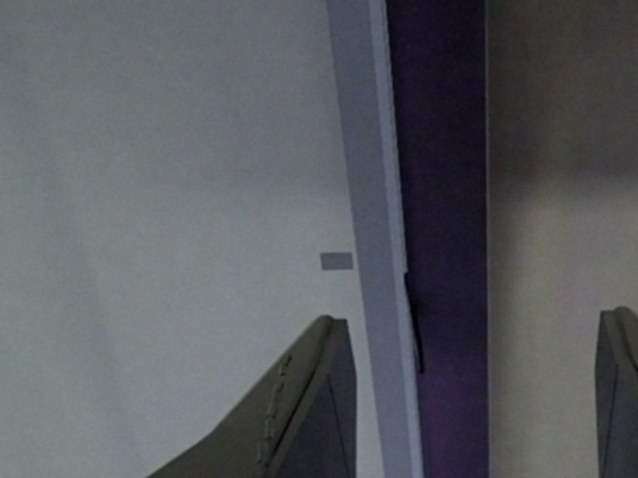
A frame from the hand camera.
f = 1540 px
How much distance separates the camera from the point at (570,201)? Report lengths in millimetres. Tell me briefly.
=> Measured from the camera, the point at (570,201) is 183 mm away.
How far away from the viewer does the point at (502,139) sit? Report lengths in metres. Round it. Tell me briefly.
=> The point at (502,139) appears at a camera distance of 0.17 m.
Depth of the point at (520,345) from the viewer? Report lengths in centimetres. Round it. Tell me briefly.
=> The estimated depth of the point at (520,345) from the camera is 21 cm.
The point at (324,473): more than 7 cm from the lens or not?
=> Yes
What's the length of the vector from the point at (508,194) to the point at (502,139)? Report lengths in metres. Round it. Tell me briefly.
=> The distance from the point at (508,194) to the point at (502,139) is 0.01 m.
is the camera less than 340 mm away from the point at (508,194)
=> Yes
